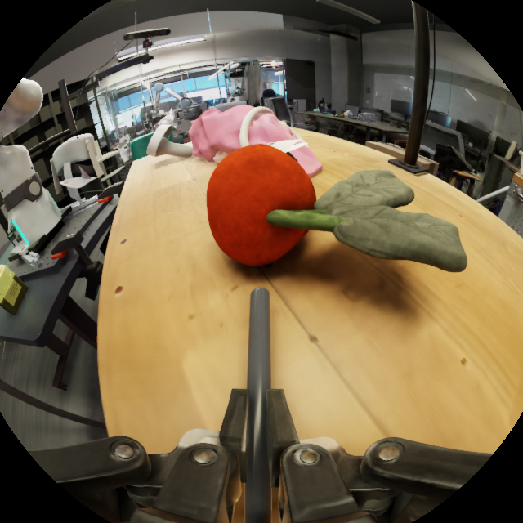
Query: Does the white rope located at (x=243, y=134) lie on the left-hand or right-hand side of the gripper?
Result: Left
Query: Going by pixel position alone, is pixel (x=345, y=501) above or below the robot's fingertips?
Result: Below
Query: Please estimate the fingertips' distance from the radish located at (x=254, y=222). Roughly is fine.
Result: 10 cm
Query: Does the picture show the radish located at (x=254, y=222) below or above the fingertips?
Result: Above
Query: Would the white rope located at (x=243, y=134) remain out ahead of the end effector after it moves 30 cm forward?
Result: No
